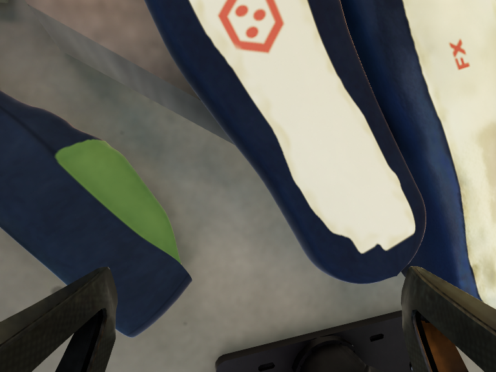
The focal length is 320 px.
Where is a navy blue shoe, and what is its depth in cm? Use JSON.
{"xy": [363, 188], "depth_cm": 15.0}
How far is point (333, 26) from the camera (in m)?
0.15
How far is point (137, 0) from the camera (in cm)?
20.4
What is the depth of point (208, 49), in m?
0.14
